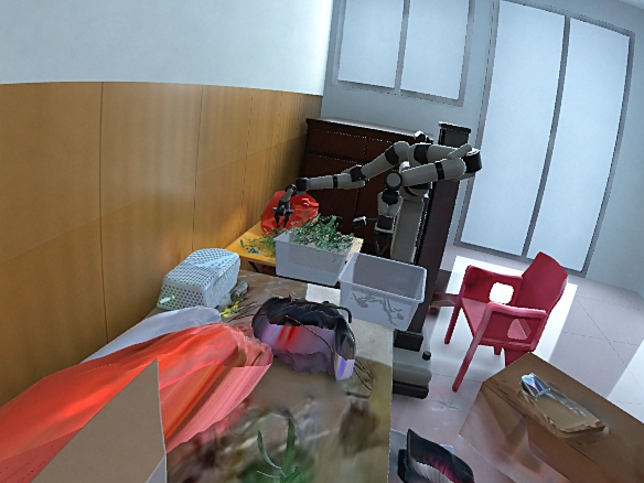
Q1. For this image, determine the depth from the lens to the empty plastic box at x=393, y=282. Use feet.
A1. 5.4 ft

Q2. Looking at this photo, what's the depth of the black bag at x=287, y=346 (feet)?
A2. 3.8 ft

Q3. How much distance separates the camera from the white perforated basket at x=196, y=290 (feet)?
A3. 4.2 ft

